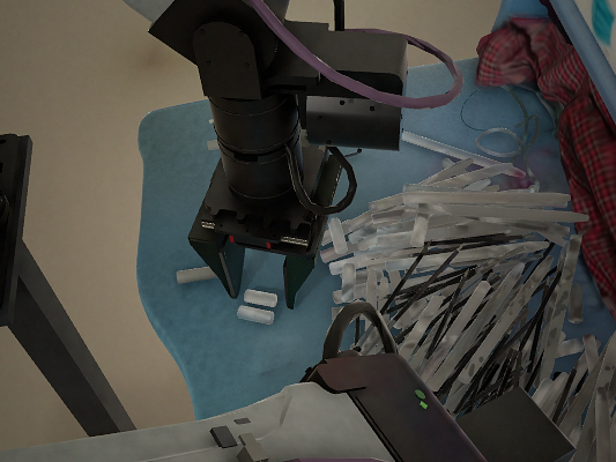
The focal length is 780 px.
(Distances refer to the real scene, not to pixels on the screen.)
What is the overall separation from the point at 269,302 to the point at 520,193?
0.701 ft

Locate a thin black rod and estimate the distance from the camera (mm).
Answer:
(556,280), 587 mm

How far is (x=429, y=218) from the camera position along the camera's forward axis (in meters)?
0.63

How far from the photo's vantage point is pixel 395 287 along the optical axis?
600 millimetres

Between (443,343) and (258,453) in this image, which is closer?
(258,453)

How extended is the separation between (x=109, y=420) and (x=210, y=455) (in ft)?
2.76

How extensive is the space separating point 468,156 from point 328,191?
0.17 meters

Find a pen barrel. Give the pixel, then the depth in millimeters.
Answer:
(433,364), 549 millimeters

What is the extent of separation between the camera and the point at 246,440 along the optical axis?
0.20 m

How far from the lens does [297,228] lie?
54.5 centimetres

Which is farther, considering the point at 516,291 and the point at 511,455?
the point at 516,291

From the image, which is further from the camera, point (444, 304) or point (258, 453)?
point (444, 304)

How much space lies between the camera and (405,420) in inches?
10.28

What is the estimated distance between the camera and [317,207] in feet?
1.76

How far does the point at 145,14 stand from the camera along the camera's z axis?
0.43 metres

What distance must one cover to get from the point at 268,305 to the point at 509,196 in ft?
0.68

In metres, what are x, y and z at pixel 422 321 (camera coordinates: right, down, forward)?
(0.083, 0.066, 0.569)

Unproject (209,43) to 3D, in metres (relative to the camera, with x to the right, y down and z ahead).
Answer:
(-0.054, -0.103, 0.427)

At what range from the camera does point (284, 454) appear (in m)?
0.22
